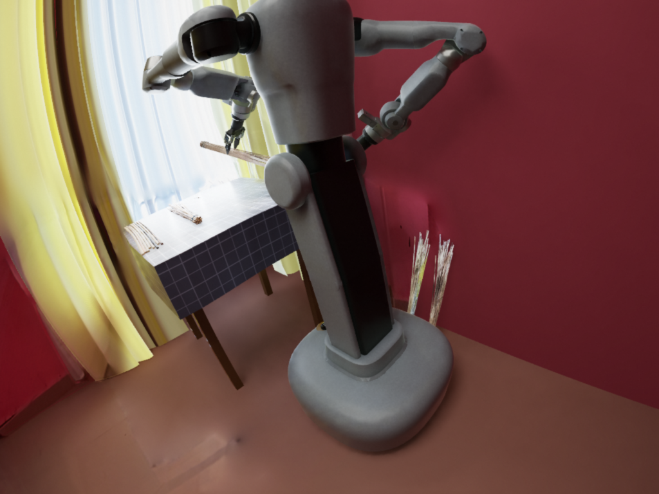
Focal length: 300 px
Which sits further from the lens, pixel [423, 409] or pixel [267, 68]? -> pixel [423, 409]
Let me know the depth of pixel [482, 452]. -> 30.1 inches
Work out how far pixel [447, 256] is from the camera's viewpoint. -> 44.8 inches
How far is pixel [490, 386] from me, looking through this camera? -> 39.3 inches
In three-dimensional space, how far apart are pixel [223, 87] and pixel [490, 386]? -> 59.3 inches
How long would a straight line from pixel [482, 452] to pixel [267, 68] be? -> 51.6 inches
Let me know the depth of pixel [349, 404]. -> 32.1 inches
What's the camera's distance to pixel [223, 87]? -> 33.7 inches
